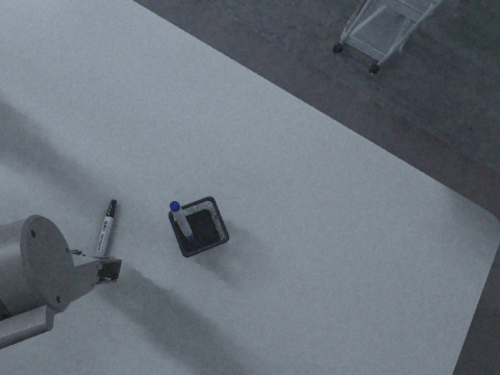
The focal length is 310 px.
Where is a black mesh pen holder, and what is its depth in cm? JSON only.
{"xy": [205, 228], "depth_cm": 58.1}
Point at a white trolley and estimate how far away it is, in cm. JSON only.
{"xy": [386, 17], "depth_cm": 167.4}
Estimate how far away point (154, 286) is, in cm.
55.3
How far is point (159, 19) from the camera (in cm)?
68.6
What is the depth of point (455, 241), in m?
0.614
